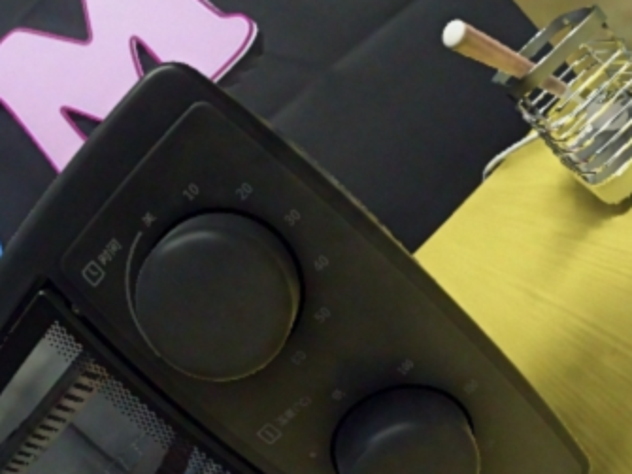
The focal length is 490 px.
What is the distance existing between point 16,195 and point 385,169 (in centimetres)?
53.3

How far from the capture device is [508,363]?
12.2cm

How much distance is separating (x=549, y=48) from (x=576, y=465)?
0.753 m

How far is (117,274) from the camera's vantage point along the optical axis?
0.116 metres

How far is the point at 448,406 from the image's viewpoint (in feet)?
0.381

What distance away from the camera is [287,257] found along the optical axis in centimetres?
11.1

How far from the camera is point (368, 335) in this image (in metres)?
0.119

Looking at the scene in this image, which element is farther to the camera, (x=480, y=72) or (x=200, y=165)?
(x=480, y=72)

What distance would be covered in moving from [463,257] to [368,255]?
32.7cm

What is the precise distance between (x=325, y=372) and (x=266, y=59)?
586 mm

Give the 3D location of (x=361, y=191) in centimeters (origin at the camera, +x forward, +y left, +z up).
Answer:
(68.3, -6.3, 6.3)

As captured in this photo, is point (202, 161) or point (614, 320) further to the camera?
point (614, 320)

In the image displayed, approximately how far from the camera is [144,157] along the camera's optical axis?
11.1cm

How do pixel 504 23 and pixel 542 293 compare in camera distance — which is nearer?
pixel 542 293

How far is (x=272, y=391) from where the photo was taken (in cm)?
12.1

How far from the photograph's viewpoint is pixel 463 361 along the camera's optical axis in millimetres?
120

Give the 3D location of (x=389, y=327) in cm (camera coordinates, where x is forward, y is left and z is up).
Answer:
(11.8, -1.8, -2.2)
